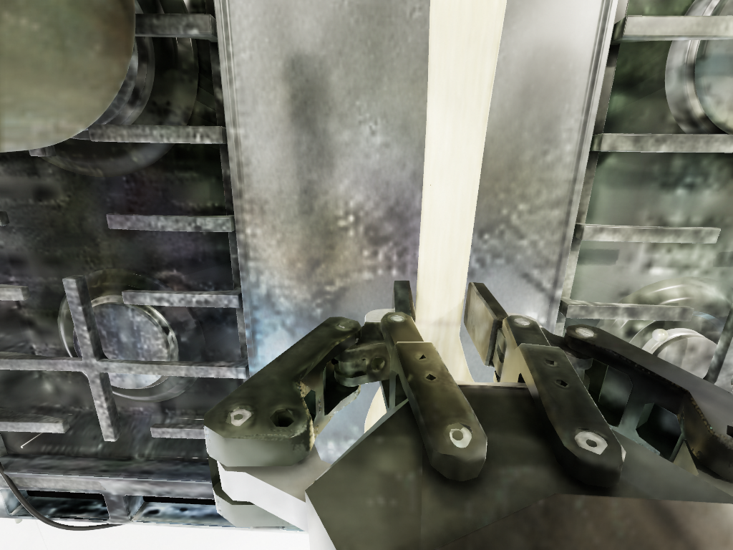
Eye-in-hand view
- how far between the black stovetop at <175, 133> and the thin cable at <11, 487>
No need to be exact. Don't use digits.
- thirty-six centimetres
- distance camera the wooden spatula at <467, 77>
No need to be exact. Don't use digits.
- thirteen centimetres
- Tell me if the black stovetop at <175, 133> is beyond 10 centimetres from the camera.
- yes
